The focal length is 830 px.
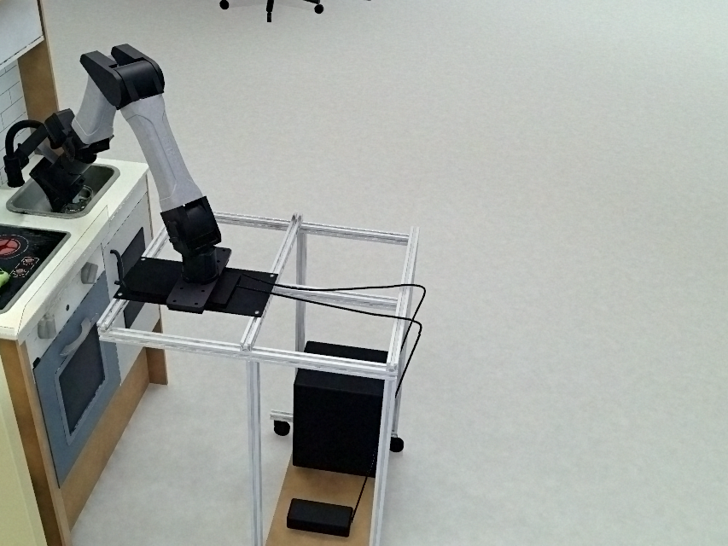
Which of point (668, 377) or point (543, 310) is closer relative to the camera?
point (668, 377)

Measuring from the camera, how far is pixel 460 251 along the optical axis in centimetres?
297.4

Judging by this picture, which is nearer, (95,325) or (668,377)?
(95,325)

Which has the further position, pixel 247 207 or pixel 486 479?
pixel 247 207

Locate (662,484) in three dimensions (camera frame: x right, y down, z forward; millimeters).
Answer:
(758, 536, 2113)

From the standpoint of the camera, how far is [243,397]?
2285 millimetres

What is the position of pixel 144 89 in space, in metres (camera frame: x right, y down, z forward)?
(-0.381, -0.319, 1.432)

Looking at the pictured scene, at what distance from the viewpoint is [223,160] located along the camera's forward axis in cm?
345.3

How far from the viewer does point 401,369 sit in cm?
198.7

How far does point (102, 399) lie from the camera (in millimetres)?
1835

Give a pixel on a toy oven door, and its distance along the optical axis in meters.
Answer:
[66, 400], 1.653 meters

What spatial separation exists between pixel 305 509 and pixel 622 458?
88.1cm

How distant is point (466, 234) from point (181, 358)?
119.8 cm

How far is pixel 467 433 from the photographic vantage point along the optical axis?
87.38 inches

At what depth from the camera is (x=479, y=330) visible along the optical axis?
2.596 metres

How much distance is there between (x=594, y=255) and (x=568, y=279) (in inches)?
8.09

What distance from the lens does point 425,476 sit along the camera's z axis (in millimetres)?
2087

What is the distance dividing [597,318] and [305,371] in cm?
121.1
